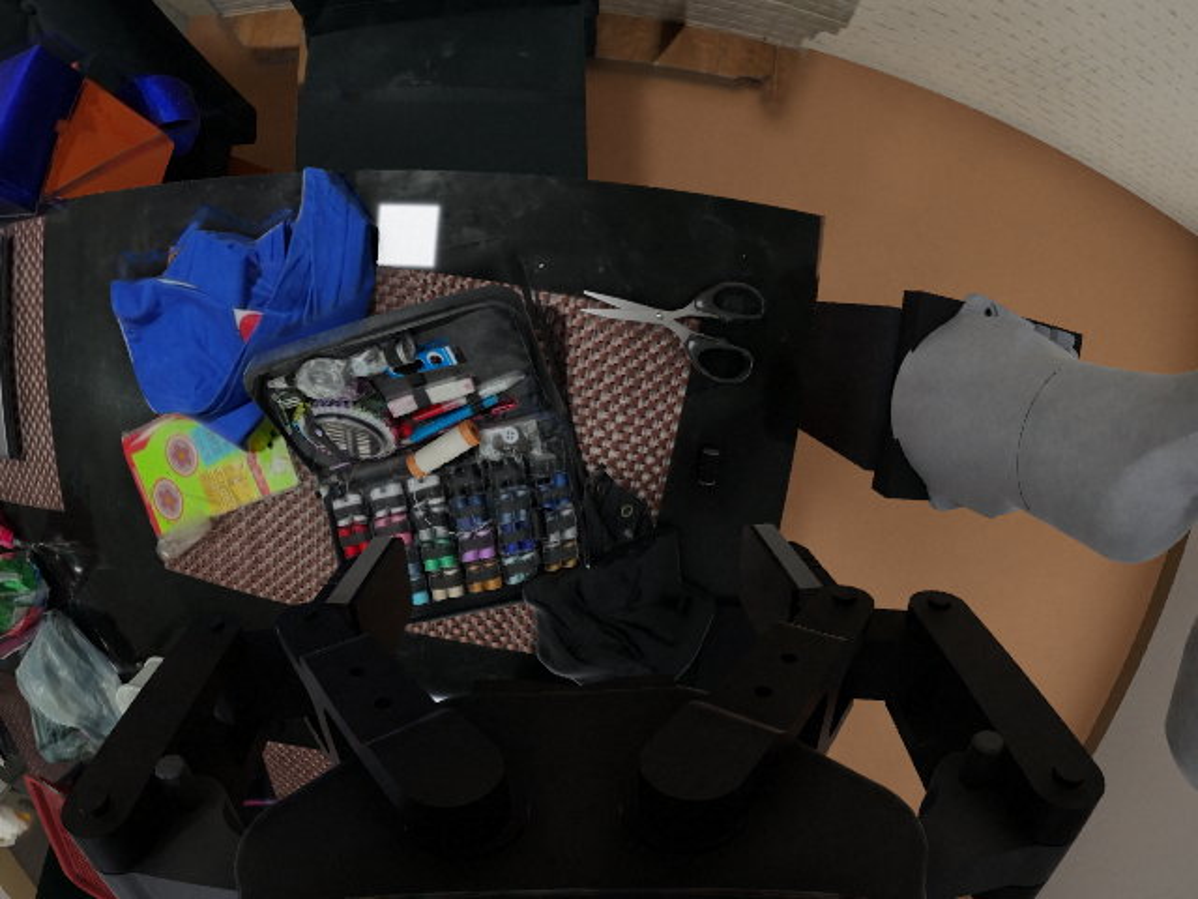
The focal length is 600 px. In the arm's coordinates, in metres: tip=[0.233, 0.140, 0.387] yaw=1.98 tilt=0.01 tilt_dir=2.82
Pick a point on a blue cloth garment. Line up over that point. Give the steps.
Blue cloth garment: pixel (324, 270)
Where the gripper would land: (570, 385)
Offset right in the picture ≈ -0.170 m
Offset up in the picture ≈ 0.094 m
Picture right, in the arm's axes = (cos(yaw), sin(yaw)) = (cos(1.98), sin(1.98)) = (-0.398, 0.917)
Picture up, in the arm's axes = (-sin(yaw), cos(yaw)) = (-0.917, -0.398)
Move = offset right × picture right + offset up × picture up = -0.170 × (-0.398, 0.917) + 0.094 × (-0.917, -0.398) = (-0.019, -0.193) m
Goal = tip + move = (0.233, 0.140) + (-0.019, -0.193) = (0.214, -0.053) m
Length of the move = √((-0.019)² + (-0.193)²) = 0.194 m
Lined up before moving (within 0.02 m)? 0.194 ≥ 0.02, so no
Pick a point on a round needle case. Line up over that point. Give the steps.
Round needle case: pixel (324, 429)
Where the gripper would land: (570, 385)
Offset right in the picture ≈ -0.171 m
Offset up in the picture ≈ -0.014 m
Picture right, in the arm's axes = (cos(yaw), sin(yaw)) = (cos(1.98), sin(1.98)) = (-0.398, 0.917)
Picture up, in the arm's axes = (-sin(yaw), cos(yaw)) = (-0.917, -0.398)
Move = offset right × picture right + offset up × picture up = -0.171 × (-0.398, 0.917) + (-0.014) × (-0.917, -0.398) = (0.081, -0.151) m
Goal = tip + move = (0.233, 0.140) + (0.081, -0.151) = (0.314, -0.011) m
Length of the move = √(0.081² + (-0.151)²) = 0.171 m
Lined up before moving (within 0.02 m)? 0.171 ≥ 0.02, so no
